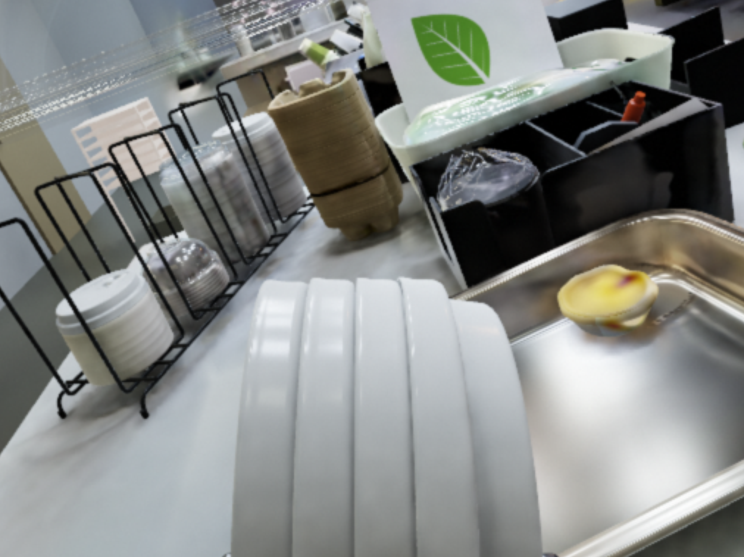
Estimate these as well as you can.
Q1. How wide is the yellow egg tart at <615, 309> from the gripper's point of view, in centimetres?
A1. around 6.7 cm

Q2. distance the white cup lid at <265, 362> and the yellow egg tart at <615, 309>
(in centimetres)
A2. around 40.0 cm

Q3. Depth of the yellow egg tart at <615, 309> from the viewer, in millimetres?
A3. around 453 mm

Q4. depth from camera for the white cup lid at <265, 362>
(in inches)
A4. around 4.1 in

